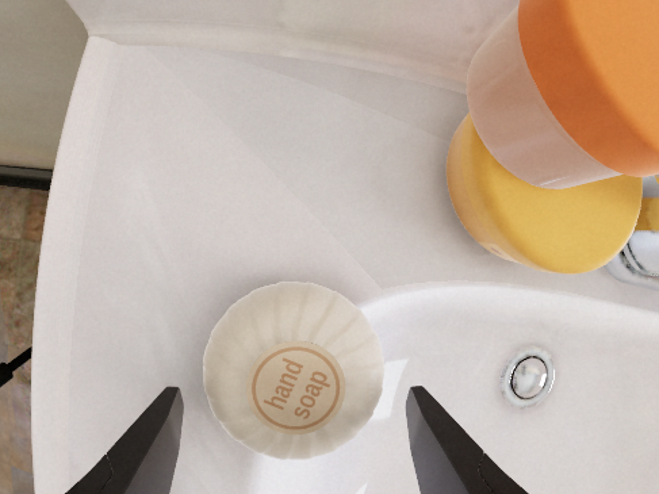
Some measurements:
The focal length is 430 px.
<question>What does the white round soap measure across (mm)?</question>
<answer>56 millimeters</answer>
